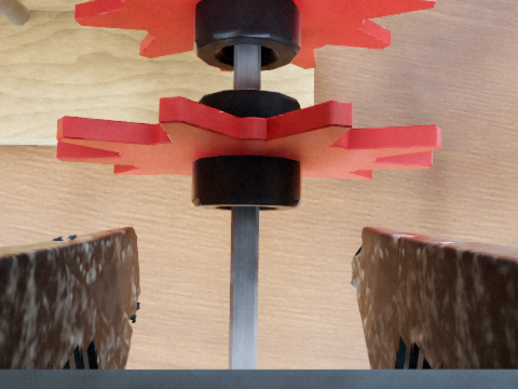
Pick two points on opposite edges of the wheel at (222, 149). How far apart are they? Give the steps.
Real span: about 7.8 cm
Edge pixels: (57, 149), (436, 149)
Span in the image = 436 - 57 = 379 px
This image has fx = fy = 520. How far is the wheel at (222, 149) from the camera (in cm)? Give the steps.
Depth = focal length * real span / span in the image = 520 * 7.8 / 379 = 10.7 cm
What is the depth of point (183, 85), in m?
0.178
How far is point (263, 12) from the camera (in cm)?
10.9
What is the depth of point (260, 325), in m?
0.183
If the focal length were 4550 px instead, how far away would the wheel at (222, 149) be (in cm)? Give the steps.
Depth = focal length * real span / span in the image = 4550 * 7.8 / 379 = 93.6 cm
